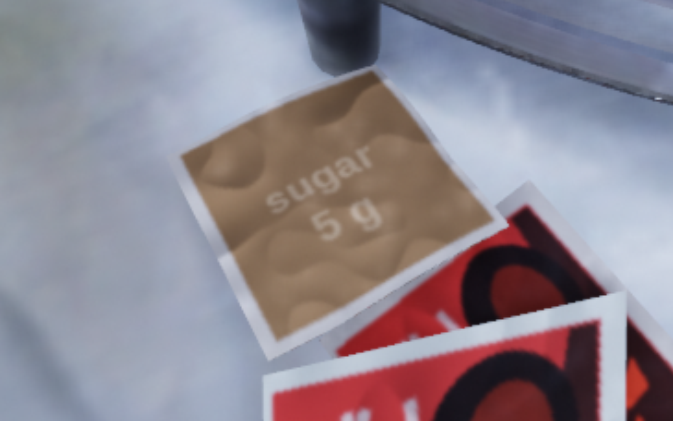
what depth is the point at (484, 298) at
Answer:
I'd estimate 0.157 m.
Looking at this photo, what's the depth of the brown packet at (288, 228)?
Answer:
The brown packet at (288, 228) sits about 0.159 m away.
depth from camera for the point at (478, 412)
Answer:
0.146 m or so.
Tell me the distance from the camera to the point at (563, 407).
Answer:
It's 0.145 m away.
